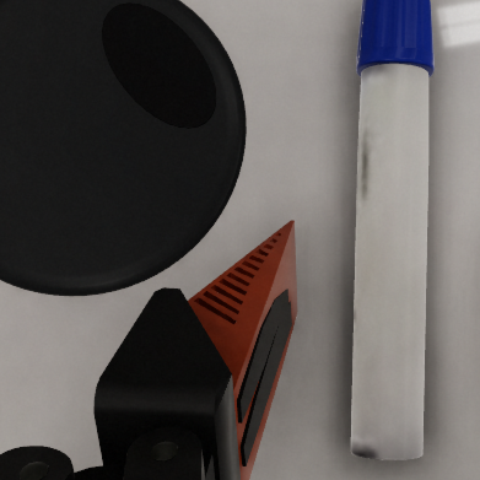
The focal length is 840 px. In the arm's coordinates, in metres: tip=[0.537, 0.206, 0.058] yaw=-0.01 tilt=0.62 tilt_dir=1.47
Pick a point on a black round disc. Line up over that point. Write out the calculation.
Black round disc: at (12, 158)
Spot straight below the gripper: (389, 279)
Gap right in the picture ≈ -0.100 m
Gap up in the picture ≈ 0.030 m
Picture right, in the arm's axes = (cos(yaw), sin(yaw)) = (cos(-0.01), sin(-0.01)) = (1.000, -0.010)
Picture up, in the arm's axes = (-sin(yaw), cos(yaw)) = (0.010, 1.000)
Move = gap right × picture right + gap up × picture up = -0.100 × (1.000, -0.010) + 0.030 × (0.010, 1.000) = (-0.100, 0.031) m
New position = tip + move = (0.537, 0.206) + (-0.100, 0.031) = (0.437, 0.237) m
Length of the move = √((-0.100)² + 0.031²) = 0.105 m
Lined up before the move (within 0.02 m)? 0.105 ≥ 0.02, so no
